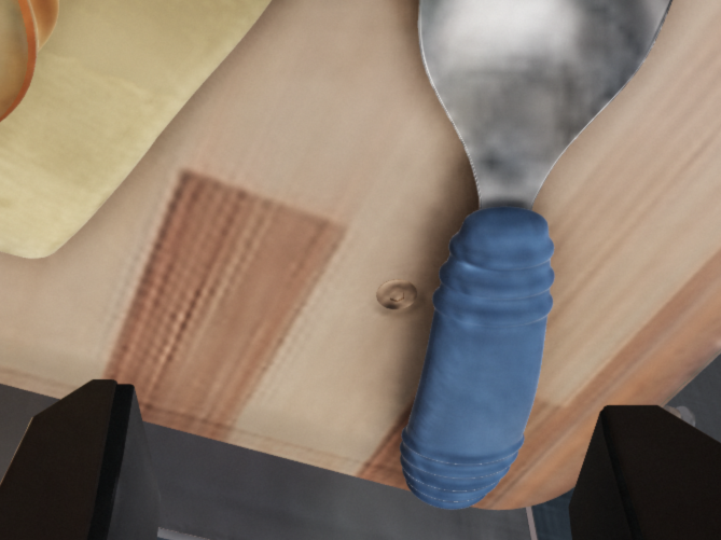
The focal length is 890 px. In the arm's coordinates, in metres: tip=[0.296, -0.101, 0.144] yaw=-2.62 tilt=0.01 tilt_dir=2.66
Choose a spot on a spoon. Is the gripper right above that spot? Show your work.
Spoon: pixel (545, 4)
Spot straight below the gripper: (357, 196)
Offset right in the picture ≈ 0.024 m
Offset up in the picture ≈ 0.034 m
Picture right, in the arm's axes = (cos(yaw), sin(yaw)) = (cos(-2.62), sin(-2.62)) = (-0.867, -0.498)
Picture up, in the arm's axes = (-sin(yaw), cos(yaw)) = (0.498, -0.867)
Move = offset right * picture right + offset up * picture up = 0.024 * (-0.867, -0.498) + 0.034 * (0.498, -0.867) = (-0.004, -0.041) m
New position = tip + move = (0.296, -0.101) + (-0.004, -0.041) = (0.292, -0.142) m
Distance to move = sqrt((-0.004)^2 + (-0.041)^2) = 0.041 m
Lined up (within 0.02 m)? 0.041 >= 0.02, so no
